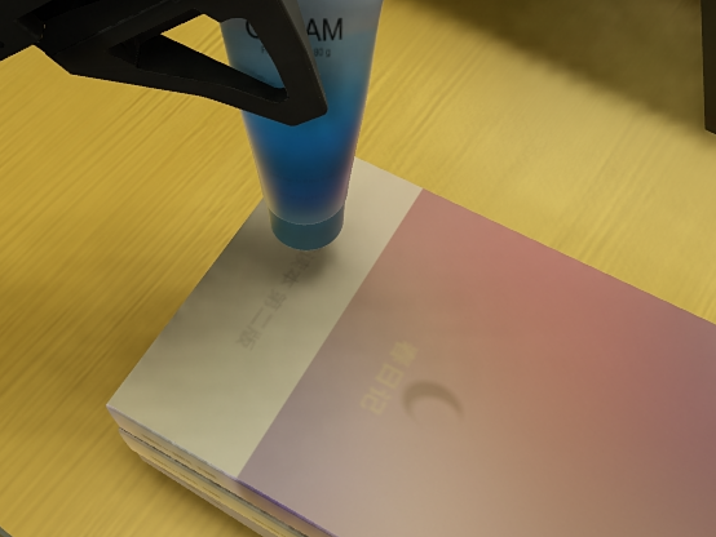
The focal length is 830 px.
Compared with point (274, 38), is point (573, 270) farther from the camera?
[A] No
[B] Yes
[B]
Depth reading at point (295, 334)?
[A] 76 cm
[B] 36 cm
[B]
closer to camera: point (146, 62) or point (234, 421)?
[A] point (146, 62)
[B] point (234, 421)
[A]
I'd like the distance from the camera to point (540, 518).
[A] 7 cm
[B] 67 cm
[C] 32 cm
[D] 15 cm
[C]
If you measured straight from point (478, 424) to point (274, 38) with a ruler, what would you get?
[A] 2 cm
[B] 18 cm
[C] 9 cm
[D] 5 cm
[B]
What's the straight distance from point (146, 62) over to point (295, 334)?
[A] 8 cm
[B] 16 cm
[B]
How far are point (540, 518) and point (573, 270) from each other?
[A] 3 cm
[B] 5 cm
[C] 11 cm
[C]
